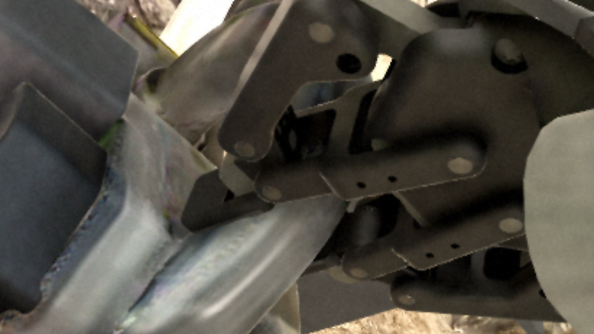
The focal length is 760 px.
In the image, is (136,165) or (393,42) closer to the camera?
(393,42)

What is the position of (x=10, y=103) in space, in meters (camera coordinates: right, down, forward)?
(-0.091, -0.020, 0.242)

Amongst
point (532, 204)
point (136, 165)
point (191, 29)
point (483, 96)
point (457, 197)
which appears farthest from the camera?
point (191, 29)

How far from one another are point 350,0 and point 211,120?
8.14 inches

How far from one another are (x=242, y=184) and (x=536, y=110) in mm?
95

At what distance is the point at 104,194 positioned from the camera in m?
0.24

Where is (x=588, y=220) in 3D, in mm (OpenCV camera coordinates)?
(33, 6, 87)

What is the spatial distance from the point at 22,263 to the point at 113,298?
3.1 centimetres

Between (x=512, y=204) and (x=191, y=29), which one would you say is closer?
(x=512, y=204)

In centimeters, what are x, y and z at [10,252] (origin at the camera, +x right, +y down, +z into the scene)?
(-8.5, 2.5, 22.2)

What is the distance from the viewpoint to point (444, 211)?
0.684ft

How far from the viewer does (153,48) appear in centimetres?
40.2

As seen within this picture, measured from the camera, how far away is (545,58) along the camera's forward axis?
0.15 metres

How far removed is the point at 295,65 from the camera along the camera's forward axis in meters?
0.18

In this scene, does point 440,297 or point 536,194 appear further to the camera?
point 440,297

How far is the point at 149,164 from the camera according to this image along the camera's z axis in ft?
0.89

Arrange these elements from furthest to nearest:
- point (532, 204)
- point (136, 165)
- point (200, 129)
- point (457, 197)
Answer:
point (200, 129)
point (136, 165)
point (457, 197)
point (532, 204)

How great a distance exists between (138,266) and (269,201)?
54 millimetres

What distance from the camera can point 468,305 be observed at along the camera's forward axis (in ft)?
0.77

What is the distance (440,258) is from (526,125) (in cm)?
5.2

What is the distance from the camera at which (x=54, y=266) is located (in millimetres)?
229

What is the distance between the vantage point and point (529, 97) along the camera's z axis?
0.17 metres
